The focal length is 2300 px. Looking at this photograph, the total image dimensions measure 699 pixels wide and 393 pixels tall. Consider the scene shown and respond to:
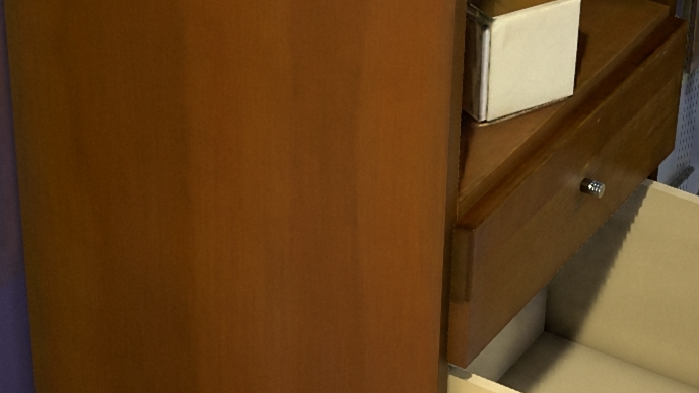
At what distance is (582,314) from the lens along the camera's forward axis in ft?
6.555

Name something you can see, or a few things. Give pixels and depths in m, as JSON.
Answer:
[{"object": "wooden furniture", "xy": [565, 207], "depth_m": 1.718}]

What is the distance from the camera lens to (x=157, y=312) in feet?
5.865

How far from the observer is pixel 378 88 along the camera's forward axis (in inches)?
61.09

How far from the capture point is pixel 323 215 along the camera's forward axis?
5.374 feet

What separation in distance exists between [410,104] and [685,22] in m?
0.368

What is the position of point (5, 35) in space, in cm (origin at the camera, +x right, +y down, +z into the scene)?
(-26.4, -12.4, 176.7)

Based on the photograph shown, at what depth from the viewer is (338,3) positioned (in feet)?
5.037

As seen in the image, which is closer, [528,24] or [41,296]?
[528,24]

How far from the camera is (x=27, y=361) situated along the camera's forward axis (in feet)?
6.365

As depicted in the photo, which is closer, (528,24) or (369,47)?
(369,47)

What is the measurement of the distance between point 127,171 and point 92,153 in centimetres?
3.3

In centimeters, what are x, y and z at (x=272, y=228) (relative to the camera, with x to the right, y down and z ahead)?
(-5.6, 2.3, 167.3)

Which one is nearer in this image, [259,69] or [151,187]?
[259,69]

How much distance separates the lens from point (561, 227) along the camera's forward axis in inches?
67.90

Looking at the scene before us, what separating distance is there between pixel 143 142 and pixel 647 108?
15.82 inches

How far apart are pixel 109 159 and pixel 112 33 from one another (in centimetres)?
11.3

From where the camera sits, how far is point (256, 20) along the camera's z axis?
62.34 inches
